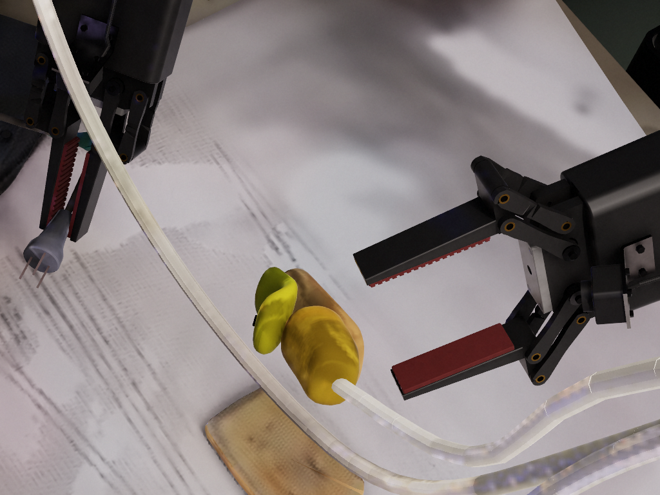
[request] Estimate how far from the lens the white cord at [592, 389] is.
[reply] Around 376mm.
[request] Let me know the depth of the grey power plug at [46, 245].
[reply] Around 858mm.
[request] Is it pixel [472, 419] or pixel [96, 46] that's farther from the camera?
[reply] Pixel [472, 419].
[request] Compute the depth of pixel [117, 359] in camera coordinates.
[reply] Around 1040mm.
[request] What's the z-distance of pixel [128, 5] from the camera?
[reply] Around 801mm.
